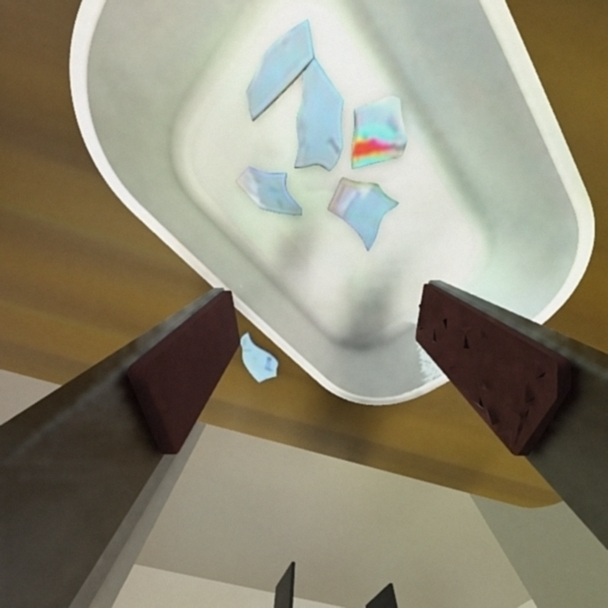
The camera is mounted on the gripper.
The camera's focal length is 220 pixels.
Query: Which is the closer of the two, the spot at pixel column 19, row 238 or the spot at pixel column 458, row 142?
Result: The spot at pixel column 458, row 142.
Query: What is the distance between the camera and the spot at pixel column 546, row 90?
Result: Roughly 137mm.
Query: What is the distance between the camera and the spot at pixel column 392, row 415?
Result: Roughly 240mm.
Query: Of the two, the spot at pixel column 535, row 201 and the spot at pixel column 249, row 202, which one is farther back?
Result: The spot at pixel column 249, row 202.
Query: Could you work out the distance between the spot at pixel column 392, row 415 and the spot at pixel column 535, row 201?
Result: Roughly 217mm.
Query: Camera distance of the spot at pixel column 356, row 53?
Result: Roughly 130mm.
